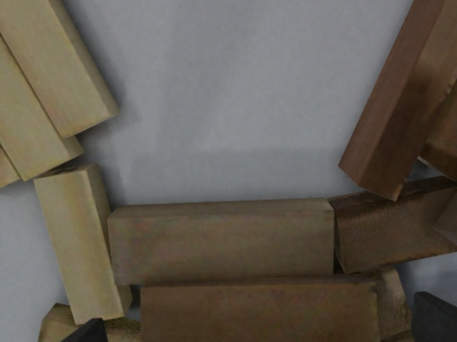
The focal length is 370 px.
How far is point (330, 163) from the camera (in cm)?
12.6
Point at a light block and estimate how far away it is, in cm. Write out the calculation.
Position in the image: (55, 36)
Opposite edges: (16, 60), (75, 28)
Span in pixels = √((75 − 16)² + (60 − 28)²) = 67 px
Actual span ≈ 1.9 cm
Distance = focal length × actual span ÷ span in pixels = 370 × 1.9 ÷ 67 = 10.5 cm
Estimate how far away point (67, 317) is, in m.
0.126
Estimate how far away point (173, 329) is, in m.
0.112
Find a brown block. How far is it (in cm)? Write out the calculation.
Position in the image: (186, 227)
Opposite edges: (110, 245), (334, 236)
Span in pixels = √((334 − 110)² + (245 − 236)²) = 224 px
Actual span ≈ 7.0 cm
Distance = focal length × actual span ÷ span in pixels = 370 × 7.0 ÷ 224 = 11.6 cm
